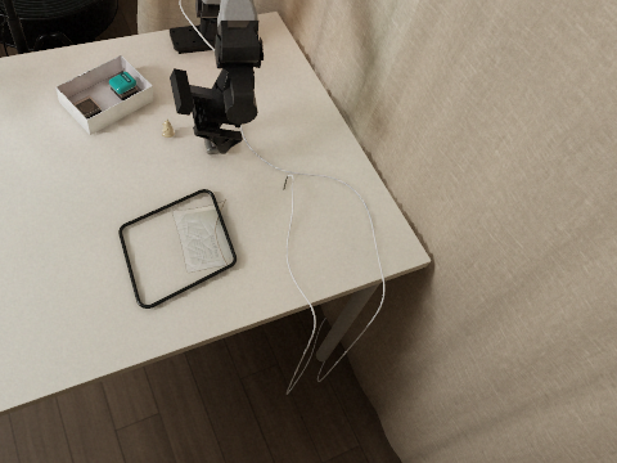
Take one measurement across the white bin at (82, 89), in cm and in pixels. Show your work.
Real size ≈ 17.5 cm
Edge pixels: (69, 112), (142, 75)
Size in the image = √((142 − 69)² + (112 − 75)²) = 82 px
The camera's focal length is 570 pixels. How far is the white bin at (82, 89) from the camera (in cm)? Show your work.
Distance = focal length × real size ÷ size in the image = 570 × 17.5 ÷ 82 = 121.6 cm
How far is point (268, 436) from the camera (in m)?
1.67
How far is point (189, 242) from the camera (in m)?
1.11
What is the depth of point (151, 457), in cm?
159.2
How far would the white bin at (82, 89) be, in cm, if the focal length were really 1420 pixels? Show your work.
Distance = focal length × real size ÷ size in the image = 1420 × 17.5 ÷ 82 = 303.0 cm
